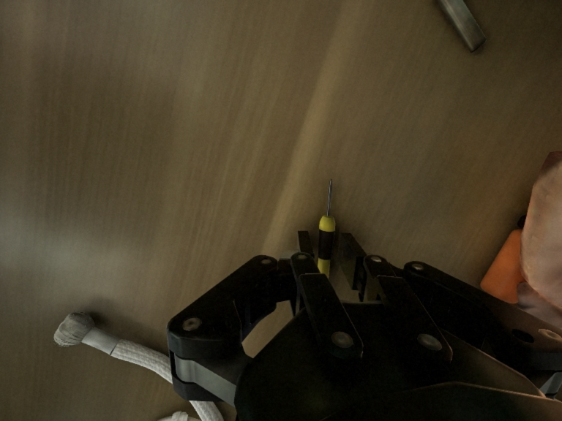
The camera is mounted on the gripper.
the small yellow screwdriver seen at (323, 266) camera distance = 17 cm
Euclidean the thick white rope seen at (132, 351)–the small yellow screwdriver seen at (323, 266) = 16 cm
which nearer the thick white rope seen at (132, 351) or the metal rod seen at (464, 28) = The metal rod
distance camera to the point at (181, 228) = 17 cm
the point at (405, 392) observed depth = 4 cm
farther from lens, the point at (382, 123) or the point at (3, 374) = The point at (3, 374)
